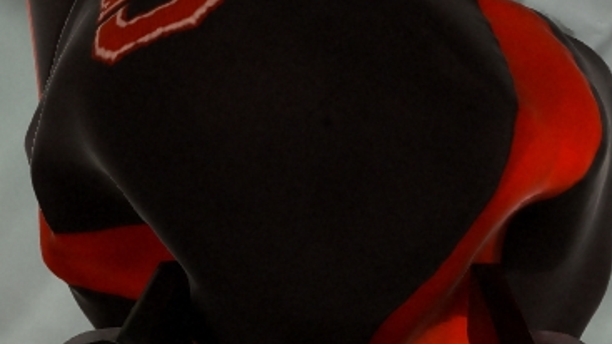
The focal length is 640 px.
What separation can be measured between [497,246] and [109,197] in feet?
0.359

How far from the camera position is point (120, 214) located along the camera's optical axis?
0.191 m

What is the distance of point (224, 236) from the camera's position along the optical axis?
13.2cm

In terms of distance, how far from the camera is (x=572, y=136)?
15.0 centimetres

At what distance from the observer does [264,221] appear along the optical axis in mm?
130

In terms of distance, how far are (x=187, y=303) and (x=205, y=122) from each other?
5.3cm

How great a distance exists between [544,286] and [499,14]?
0.081m

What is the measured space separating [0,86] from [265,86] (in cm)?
22.6

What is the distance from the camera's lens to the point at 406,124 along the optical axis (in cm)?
12.8

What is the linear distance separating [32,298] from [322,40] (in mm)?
308

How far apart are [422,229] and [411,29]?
0.046 metres

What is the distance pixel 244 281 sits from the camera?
0.444 ft

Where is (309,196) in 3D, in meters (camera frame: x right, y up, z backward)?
(0.001, -0.005, -0.129)

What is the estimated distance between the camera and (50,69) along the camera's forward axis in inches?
8.33

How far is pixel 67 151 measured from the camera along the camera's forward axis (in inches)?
6.56

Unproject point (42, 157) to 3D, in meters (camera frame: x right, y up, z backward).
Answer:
(-0.070, 0.004, -0.175)

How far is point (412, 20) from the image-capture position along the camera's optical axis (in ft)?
0.472

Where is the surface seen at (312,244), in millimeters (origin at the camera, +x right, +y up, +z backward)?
(2, -15, -130)
